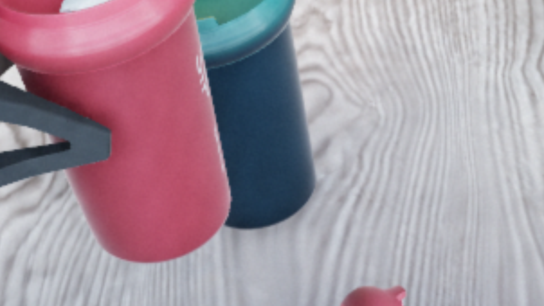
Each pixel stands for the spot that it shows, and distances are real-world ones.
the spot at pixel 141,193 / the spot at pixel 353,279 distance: 6 inches
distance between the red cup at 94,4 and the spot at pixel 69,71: 1 inch
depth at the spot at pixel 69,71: 22 inches
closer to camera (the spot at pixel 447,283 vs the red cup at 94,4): the red cup at 94,4
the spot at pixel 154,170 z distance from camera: 23 inches
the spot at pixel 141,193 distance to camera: 23 inches
